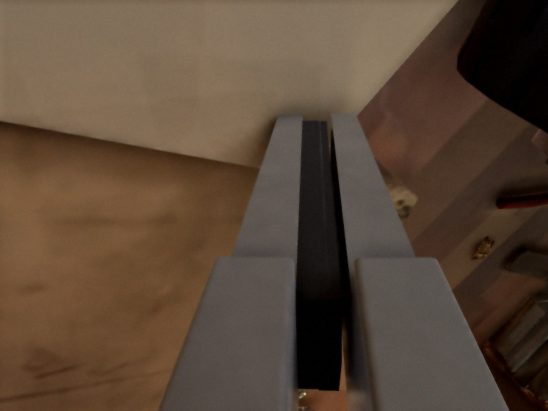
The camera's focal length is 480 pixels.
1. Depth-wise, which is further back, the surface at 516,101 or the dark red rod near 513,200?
The dark red rod near 513,200, it's more distant.
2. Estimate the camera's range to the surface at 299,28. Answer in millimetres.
About 69 mm.
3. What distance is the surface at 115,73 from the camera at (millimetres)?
The surface at 115,73 sits about 66 mm away.
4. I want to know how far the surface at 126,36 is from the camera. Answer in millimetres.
Approximately 62 mm.
